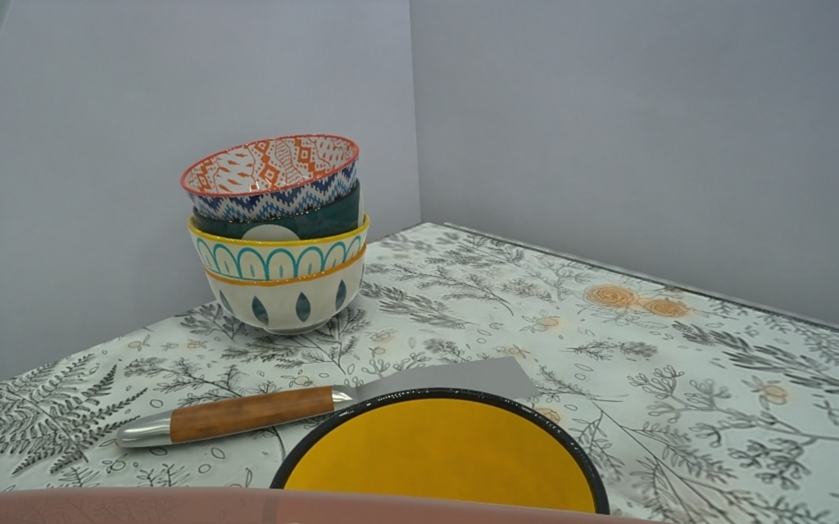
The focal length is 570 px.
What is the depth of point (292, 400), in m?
0.306
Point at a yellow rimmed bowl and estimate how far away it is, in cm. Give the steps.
Location: (288, 264)
Opposite edges: (196, 248), (362, 245)
Size in the image = √((362 - 196)² + (248 - 245)²) = 166 px
True size ≈ 10.5 cm
Depth = focal length · true size / size in the image = 570 · 10.5 / 166 = 36.1 cm
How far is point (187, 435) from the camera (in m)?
0.292
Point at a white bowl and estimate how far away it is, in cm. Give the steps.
Location: (328, 291)
Opposite edges: (219, 303), (362, 282)
Size in the image = √((362 - 219)² + (303 - 282)²) = 145 px
True size ≈ 9.5 cm
Depth = focal length · true size / size in the image = 570 · 9.5 / 145 = 37.3 cm
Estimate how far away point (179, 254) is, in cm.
48.6
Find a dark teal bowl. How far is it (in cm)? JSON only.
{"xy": [317, 221], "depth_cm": 34.7}
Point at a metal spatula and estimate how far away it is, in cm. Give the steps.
Location: (196, 427)
Opposite edges: (119, 428), (527, 376)
Size in the image = √((527 - 119)² + (428 - 376)²) = 411 px
True size ≈ 22.5 cm
Depth = focal length · true size / size in the image = 570 · 22.5 / 411 = 31.2 cm
